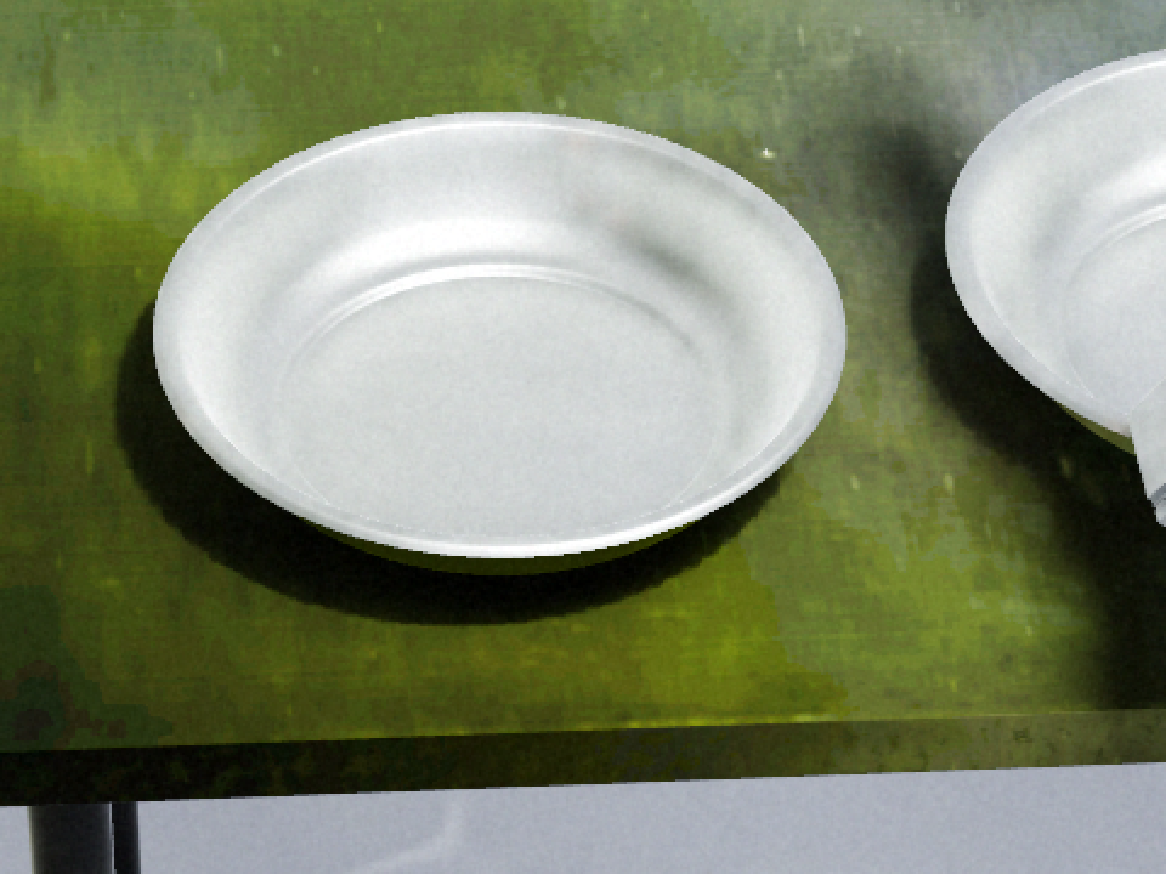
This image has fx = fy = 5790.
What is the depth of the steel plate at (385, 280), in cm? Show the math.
Actual size ~ 16.6 cm
Edges: (153, 343), (844, 343)
Apparent size = 844 - 153 = 691 px
Depth = focal length * actual size / apparent size = 5790 * 16.6 / 691 = 139.1 cm
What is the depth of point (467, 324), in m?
1.44
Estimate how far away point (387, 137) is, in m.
1.45
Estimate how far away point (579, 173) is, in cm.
145.2
